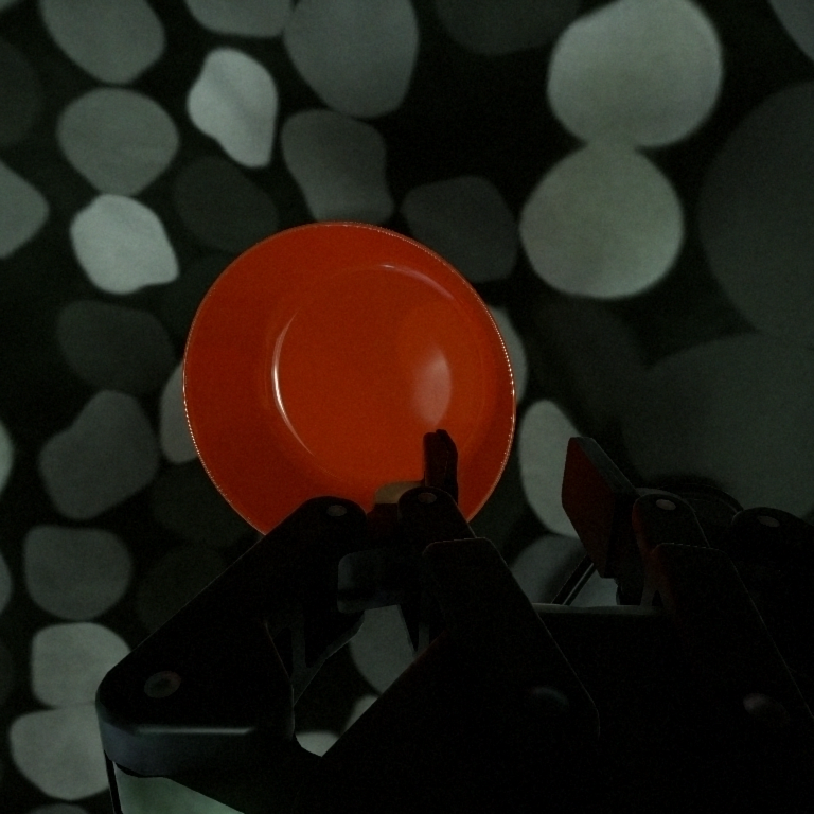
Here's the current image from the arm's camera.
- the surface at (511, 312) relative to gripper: right 1.4cm; up 2.9cm; forward 7.6cm
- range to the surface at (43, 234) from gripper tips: 19.5cm
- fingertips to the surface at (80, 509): 15.6cm
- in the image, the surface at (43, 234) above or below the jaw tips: above
